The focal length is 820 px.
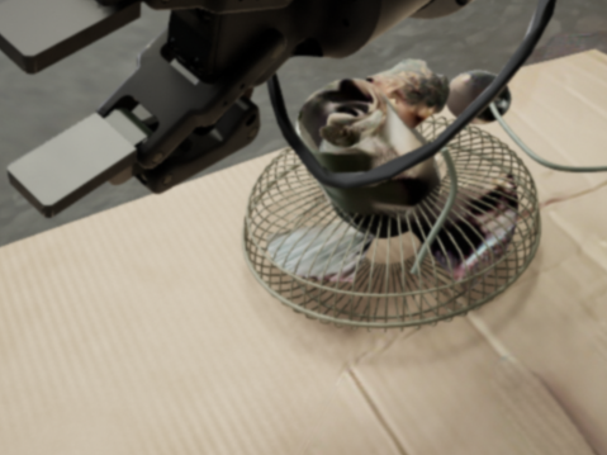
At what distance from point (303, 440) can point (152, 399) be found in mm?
113

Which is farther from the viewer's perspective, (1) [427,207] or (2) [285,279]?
(2) [285,279]

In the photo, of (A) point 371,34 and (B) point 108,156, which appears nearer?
(B) point 108,156

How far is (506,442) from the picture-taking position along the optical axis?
0.53 m

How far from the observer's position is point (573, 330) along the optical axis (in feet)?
1.95

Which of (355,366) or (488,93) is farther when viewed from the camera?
(355,366)

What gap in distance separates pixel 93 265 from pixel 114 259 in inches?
0.72

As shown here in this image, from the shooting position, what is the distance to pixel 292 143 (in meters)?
0.30

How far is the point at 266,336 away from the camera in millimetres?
610

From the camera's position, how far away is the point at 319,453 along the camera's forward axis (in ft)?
1.75

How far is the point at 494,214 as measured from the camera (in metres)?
0.64

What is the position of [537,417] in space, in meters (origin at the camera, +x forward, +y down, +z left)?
(0.543, 0.126, -0.155)

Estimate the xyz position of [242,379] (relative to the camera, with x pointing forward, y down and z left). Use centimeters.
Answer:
(58.2, 10.8, 4.3)

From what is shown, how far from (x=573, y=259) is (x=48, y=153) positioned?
483 millimetres

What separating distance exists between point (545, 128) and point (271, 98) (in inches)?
20.10

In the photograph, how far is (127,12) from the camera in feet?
0.73

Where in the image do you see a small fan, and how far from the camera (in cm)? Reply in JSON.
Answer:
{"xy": [469, 256], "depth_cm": 61.5}

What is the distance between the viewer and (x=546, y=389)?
0.56 meters
